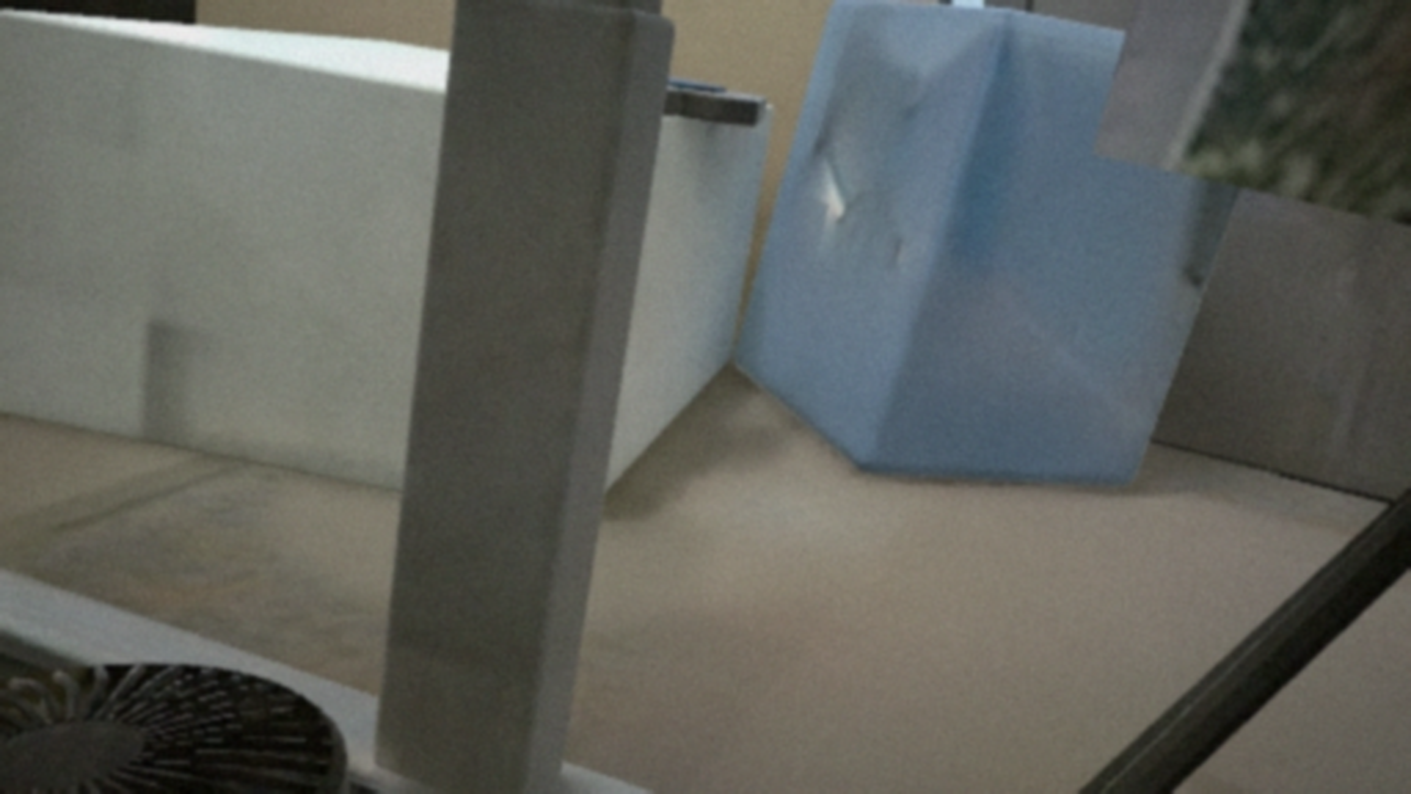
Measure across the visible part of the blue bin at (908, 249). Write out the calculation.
True span ≈ 44.2 cm
Edges: (931, 476), (1057, 19)
Apparent span = √((1057 − 931)² + (476 − 19)²) = 474 px
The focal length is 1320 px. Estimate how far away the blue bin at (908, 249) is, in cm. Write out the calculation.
Depth = focal length × true span ÷ apparent span = 1320 × 44.2 ÷ 474 = 123.1 cm
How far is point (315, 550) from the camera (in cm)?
92.0
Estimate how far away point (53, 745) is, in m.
0.503
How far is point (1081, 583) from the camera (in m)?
1.107
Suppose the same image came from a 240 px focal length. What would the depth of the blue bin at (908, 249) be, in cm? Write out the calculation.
Depth = focal length × true span ÷ apparent span = 240 × 44.2 ÷ 474 = 22.4 cm
